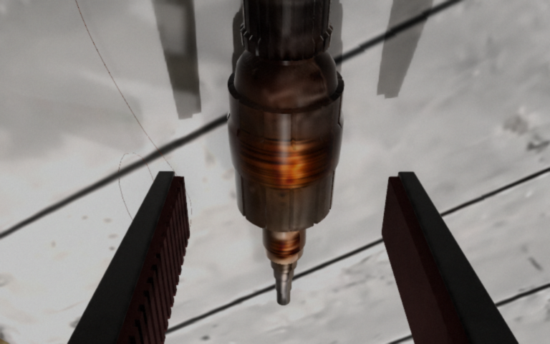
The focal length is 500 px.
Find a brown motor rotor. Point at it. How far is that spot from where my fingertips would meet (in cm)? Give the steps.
Where the fingertips would meet: at (286, 199), depth ~ 15.6 cm
Brown motor rotor: at (268, 149), depth ~ 14.2 cm
Forward = object depth - fingertip depth = 14.2 - 15.6 = -1.4 cm
Right of the fingertips ~ -0.5 cm
Down from the fingertips ~ -1.5 cm
Straight-line distance = sqrt(forward**2 + right**2 + down**2) = sqrt((-1.4)**2 + (-0.5)**2 + (-1.5)**2) = 2.1 cm
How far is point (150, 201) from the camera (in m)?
0.13
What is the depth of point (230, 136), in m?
0.15
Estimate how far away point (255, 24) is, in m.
0.13
